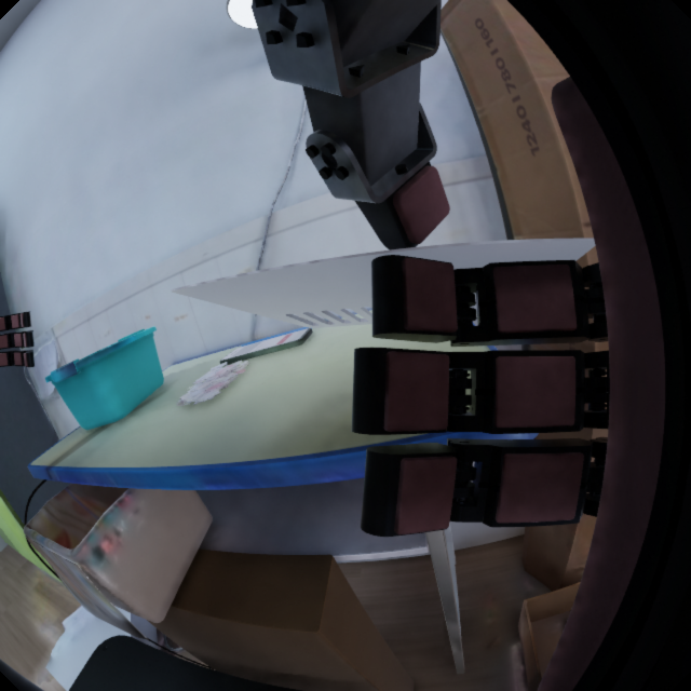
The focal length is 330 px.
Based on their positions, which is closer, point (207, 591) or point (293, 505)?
point (207, 591)

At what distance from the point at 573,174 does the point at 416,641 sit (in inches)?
38.04

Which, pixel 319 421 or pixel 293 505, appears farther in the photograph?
pixel 293 505

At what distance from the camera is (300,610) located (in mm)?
236

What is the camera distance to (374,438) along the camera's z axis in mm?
201

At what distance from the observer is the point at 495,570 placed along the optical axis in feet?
2.221

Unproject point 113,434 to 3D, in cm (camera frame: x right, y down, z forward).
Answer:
(-31.0, 11.9, 35.1)

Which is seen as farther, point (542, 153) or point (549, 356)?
point (542, 153)

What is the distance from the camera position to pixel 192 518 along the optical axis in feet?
1.110

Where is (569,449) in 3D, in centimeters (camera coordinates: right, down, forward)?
(7.4, 3.4, 8.7)

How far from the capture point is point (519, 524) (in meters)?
0.087

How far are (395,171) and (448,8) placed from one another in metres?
0.507

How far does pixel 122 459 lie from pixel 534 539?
2.634 ft

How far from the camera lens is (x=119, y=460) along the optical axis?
0.268 meters

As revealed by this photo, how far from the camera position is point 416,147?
0.310ft

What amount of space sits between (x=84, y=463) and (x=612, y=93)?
0.468 metres

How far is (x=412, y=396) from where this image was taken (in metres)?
0.094
